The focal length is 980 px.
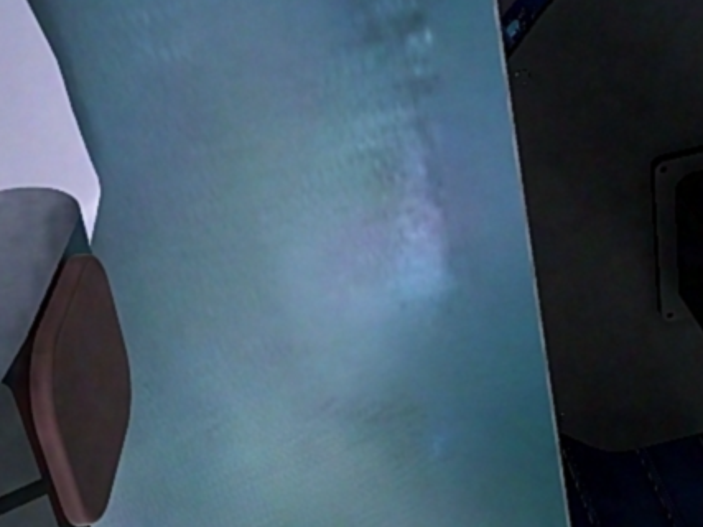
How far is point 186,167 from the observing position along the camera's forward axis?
23.3 centimetres

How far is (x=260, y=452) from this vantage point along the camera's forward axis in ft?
0.936

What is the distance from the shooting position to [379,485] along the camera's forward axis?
0.977 ft

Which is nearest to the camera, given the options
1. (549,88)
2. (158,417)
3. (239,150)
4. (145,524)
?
(239,150)

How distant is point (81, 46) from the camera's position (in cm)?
21.5

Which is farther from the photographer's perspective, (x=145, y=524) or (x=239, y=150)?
(x=145, y=524)

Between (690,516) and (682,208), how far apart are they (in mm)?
527

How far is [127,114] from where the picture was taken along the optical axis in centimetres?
22.4

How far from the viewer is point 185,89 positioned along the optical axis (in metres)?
0.222

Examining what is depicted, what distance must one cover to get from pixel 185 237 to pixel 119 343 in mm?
99

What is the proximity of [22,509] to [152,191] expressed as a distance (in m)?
0.125

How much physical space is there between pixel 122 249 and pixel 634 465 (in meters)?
1.140

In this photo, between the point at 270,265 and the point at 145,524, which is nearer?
the point at 270,265

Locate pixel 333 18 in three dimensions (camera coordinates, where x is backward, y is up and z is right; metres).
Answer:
(-0.217, 0.054, -0.004)

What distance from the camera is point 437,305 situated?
10.36 inches

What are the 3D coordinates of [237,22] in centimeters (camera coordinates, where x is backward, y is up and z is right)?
(-21.5, 5.3, -2.5)

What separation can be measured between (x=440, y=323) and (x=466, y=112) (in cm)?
6.3

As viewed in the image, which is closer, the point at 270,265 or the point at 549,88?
the point at 270,265

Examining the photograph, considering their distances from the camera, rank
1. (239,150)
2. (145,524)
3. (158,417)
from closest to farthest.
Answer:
(239,150), (158,417), (145,524)

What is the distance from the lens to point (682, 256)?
2.789 ft

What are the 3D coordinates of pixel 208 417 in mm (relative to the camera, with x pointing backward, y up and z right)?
(-276, -42, -39)

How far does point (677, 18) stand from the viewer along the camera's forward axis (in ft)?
2.469
